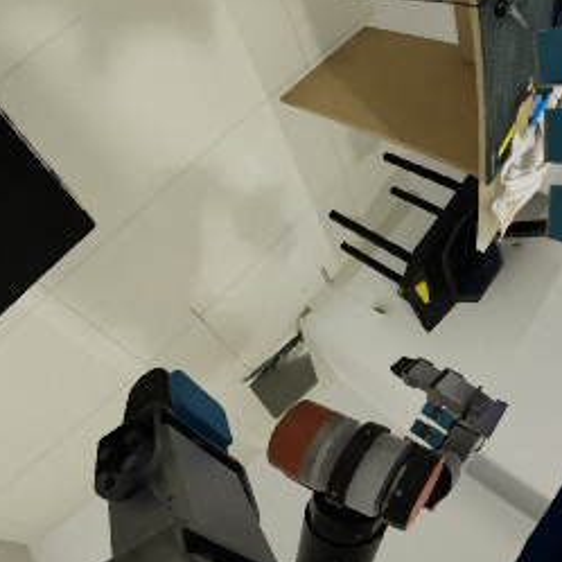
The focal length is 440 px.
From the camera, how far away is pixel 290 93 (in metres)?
1.22

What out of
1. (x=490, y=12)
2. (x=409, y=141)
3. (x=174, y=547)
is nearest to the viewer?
(x=174, y=547)

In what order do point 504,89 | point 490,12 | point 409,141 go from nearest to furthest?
point 490,12
point 504,89
point 409,141

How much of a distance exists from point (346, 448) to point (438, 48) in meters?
1.20

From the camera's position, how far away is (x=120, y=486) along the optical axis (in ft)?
0.26

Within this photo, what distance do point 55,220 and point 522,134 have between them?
776 mm

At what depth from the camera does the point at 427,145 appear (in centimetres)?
94.1

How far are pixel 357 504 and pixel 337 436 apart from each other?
5.8 centimetres

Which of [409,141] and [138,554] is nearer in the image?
[138,554]

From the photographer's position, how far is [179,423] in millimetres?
103

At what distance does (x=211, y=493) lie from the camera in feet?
0.28

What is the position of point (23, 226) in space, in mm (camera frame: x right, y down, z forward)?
(-364, -61, 547)

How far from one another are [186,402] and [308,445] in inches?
9.96

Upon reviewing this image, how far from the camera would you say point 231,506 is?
0.09 metres

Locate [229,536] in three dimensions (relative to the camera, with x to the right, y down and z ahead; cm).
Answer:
(-0.8, 4.9, 7.4)

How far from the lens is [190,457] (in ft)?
0.30

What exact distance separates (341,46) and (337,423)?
1276 mm

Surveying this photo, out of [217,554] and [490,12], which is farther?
[490,12]

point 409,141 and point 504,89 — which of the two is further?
point 409,141

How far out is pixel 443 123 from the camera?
37.75 inches

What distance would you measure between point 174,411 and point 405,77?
1202mm

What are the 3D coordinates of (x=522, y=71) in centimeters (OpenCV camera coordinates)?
(39.7, -30.8, 57.1)

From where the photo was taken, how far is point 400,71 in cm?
110.9
